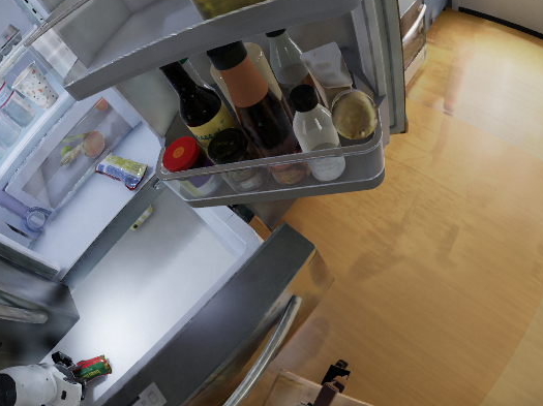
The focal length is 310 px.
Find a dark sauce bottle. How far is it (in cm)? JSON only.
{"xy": [257, 98], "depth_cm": 33.7}
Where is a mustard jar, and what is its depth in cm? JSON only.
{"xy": [357, 110], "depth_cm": 34.1}
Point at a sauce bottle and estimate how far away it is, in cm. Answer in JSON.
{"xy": [211, 111], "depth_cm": 43.4}
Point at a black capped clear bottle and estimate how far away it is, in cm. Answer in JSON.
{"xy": [315, 129], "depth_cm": 36.0}
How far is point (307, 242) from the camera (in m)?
0.505
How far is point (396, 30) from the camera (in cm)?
35.1
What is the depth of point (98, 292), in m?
0.795
